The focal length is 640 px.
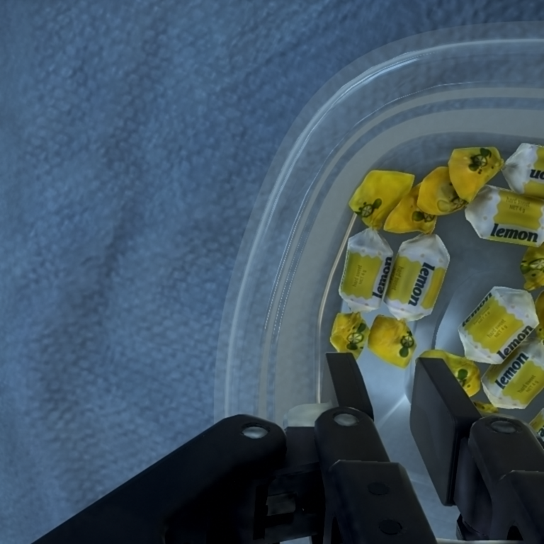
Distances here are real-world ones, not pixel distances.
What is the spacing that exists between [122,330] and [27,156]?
0.068 m

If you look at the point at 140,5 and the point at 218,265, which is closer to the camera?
the point at 140,5

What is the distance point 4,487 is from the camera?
246 millimetres

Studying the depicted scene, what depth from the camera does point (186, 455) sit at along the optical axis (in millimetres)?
109

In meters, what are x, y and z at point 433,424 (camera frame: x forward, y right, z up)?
(0.150, 0.038, -0.036)

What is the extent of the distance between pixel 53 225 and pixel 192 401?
79 millimetres

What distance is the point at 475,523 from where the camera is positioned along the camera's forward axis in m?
0.127

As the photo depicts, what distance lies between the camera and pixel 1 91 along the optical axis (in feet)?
0.695

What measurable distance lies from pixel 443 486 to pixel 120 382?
13.1cm

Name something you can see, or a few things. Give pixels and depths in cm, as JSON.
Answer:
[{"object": "sweet", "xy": [426, 259], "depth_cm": 18.9}, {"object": "wrapped candy", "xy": [370, 198], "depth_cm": 19.4}]

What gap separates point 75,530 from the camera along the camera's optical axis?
89 mm

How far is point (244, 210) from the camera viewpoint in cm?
20.5

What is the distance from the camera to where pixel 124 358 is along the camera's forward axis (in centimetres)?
23.0

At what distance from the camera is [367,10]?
0.596ft

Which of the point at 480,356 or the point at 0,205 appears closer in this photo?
the point at 480,356

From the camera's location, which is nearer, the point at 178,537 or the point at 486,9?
the point at 178,537

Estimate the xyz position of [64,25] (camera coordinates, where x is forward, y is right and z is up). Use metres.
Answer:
(0.201, -0.065, 0.078)

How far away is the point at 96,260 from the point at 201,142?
0.056 metres
